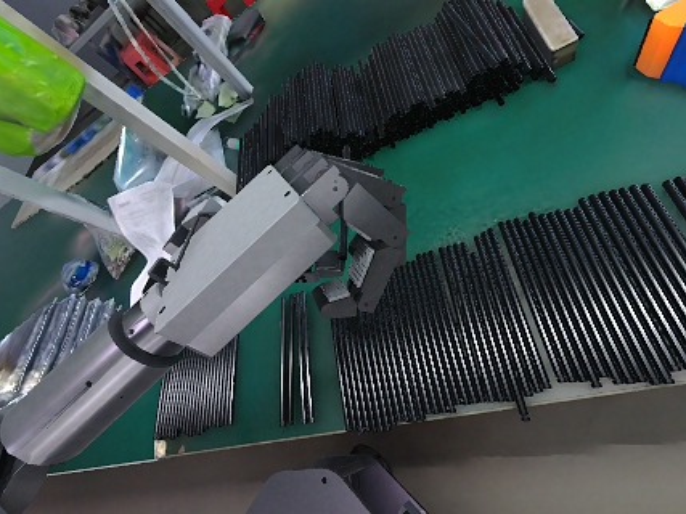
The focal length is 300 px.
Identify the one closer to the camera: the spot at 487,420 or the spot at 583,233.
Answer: the spot at 583,233
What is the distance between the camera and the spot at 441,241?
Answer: 14.8 inches
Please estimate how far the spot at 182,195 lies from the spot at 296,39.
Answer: 19.1 inches
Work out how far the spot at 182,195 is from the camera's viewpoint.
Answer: 26.3 inches
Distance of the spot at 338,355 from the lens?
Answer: 15.1 inches
